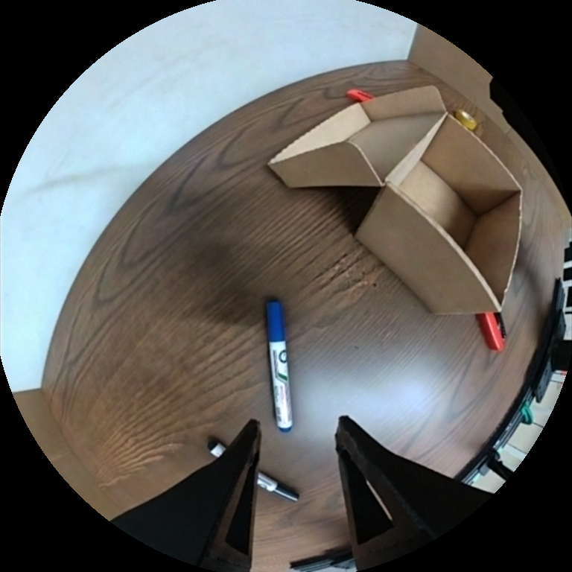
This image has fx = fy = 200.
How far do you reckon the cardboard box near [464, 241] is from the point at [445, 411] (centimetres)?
23.0

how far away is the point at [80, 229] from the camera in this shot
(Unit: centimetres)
20.0

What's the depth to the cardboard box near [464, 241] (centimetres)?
19.7

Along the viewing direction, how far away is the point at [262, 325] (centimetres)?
20.5

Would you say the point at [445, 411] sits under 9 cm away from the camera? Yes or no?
no

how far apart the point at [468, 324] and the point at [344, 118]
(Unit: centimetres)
32.8

